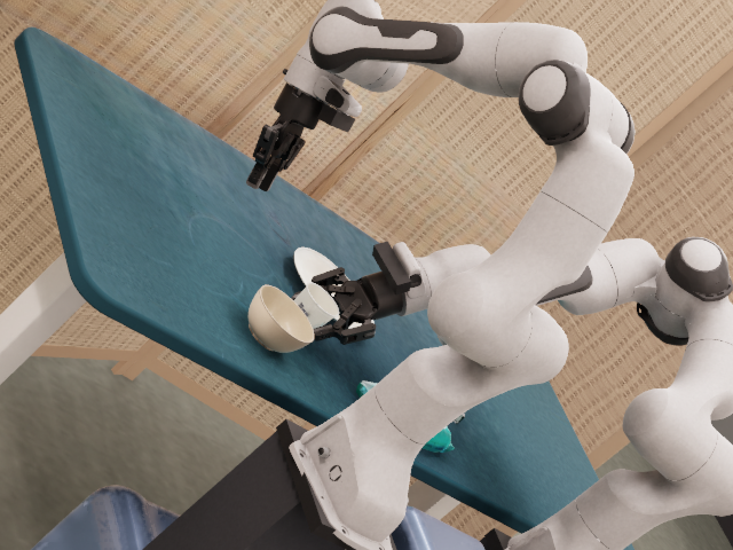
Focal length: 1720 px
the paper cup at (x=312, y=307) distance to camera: 2.74 meters.
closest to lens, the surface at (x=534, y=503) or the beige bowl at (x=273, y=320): The beige bowl at (x=273, y=320).
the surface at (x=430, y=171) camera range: 3.74 meters.
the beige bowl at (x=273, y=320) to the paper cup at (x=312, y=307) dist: 0.13 meters.
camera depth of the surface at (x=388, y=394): 2.43 meters.
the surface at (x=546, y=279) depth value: 2.35 meters.
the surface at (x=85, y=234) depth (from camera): 2.47 meters.
